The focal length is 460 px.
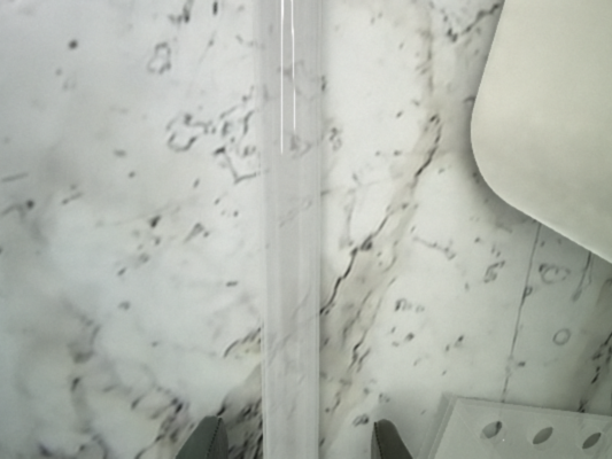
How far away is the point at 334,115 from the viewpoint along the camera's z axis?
0.107 m

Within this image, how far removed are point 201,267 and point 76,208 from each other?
0.102ft

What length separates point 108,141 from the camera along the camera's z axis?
0.330 feet

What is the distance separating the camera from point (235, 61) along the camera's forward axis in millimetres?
100

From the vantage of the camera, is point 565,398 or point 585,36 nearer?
point 585,36

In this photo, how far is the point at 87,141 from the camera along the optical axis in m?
0.100

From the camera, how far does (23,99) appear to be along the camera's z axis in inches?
3.76

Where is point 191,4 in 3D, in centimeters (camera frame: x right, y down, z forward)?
(-2.4, -4.7, 9.5)

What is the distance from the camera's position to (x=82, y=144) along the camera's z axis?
0.328 feet

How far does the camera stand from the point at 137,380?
0.391 ft

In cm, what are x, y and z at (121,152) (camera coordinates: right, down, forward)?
(-4.1, -1.7, 10.2)

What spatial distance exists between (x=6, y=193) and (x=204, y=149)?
0.044 meters

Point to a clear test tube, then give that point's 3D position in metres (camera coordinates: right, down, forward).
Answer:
[292,297], at (-0.003, 0.015, 0.103)

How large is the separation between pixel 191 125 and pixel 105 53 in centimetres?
2.2

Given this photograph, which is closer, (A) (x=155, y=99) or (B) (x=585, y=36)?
(B) (x=585, y=36)

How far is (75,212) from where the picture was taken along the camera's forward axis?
0.104m

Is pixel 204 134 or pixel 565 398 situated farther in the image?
pixel 565 398

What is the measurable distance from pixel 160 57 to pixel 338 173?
0.047 m
